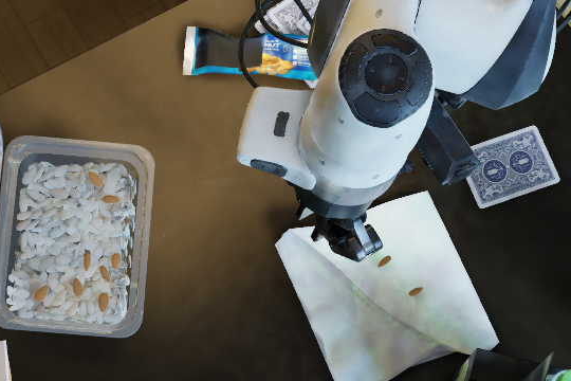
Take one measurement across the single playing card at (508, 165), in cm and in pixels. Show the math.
True size ≈ 8.8 cm
Endpoints: (467, 180), (548, 152)
Size in the image = √((548 − 467)² + (180 − 152)²) = 86 px
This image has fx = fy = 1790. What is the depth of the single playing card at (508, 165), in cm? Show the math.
Depth = focal length × true size ÷ size in the image = 1790 × 8.8 ÷ 86 = 183.2 cm
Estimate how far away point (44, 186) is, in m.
1.67
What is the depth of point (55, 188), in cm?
167.2
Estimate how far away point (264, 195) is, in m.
1.73
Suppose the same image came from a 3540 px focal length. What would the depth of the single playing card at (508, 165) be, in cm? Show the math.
Depth = focal length × true size ÷ size in the image = 3540 × 8.8 ÷ 86 = 362.2 cm
